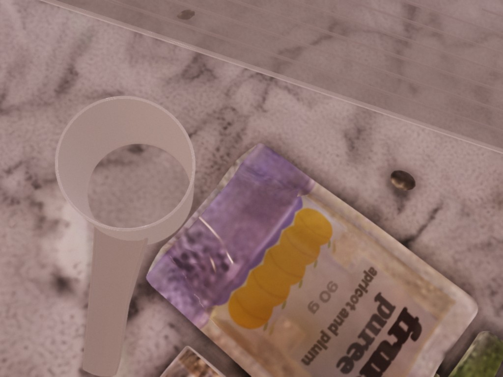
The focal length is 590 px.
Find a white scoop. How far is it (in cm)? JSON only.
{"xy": [105, 330], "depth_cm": 21.6}
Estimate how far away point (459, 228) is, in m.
0.254
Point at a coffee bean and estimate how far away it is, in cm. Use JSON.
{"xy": [396, 176], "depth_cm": 25.2}
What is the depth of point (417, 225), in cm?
25.3
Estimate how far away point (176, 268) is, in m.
0.222
